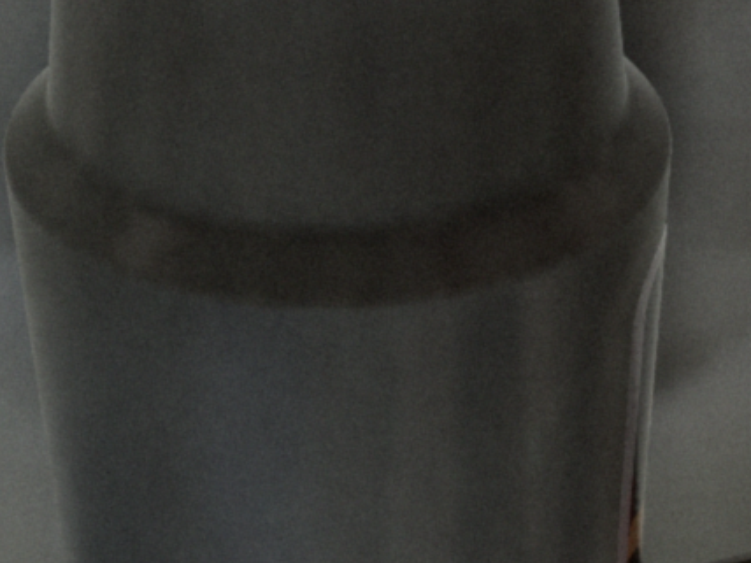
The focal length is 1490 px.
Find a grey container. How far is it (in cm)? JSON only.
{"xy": [299, 200], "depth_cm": 7.4}
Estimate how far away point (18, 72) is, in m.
0.111
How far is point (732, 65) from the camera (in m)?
0.111
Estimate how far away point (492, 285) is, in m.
0.075
